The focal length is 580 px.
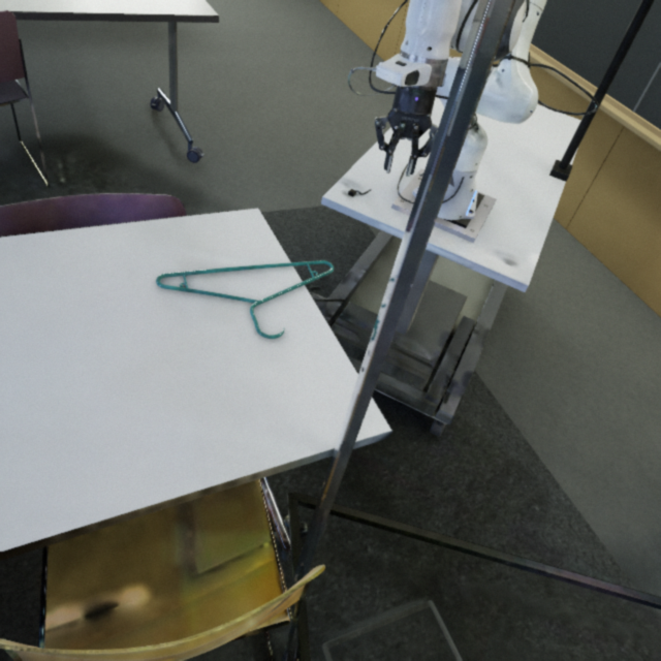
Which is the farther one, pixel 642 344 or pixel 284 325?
pixel 642 344

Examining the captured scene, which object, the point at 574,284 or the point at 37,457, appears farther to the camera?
the point at 574,284

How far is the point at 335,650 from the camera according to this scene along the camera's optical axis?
150.0 centimetres

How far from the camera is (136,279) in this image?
1272 mm

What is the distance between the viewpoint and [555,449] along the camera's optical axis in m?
2.092

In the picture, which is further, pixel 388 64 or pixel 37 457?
pixel 388 64

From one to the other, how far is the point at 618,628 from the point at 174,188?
2.510 m

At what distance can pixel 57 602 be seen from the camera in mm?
1078

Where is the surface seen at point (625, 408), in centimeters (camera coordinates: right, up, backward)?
(117.8, -31.2, -230.1)

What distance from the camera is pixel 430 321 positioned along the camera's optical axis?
7.006 feet

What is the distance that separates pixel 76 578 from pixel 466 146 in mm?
1307

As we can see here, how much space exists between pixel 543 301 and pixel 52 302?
2187mm

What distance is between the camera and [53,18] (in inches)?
87.63

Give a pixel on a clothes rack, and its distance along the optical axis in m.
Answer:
(480, 30), 0.522 m

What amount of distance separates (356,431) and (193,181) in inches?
88.56

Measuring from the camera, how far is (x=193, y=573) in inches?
46.42

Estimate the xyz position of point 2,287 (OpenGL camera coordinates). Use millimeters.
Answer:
(-676, 88, -1187)

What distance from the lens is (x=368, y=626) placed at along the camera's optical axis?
155.4cm

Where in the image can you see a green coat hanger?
(184,274)
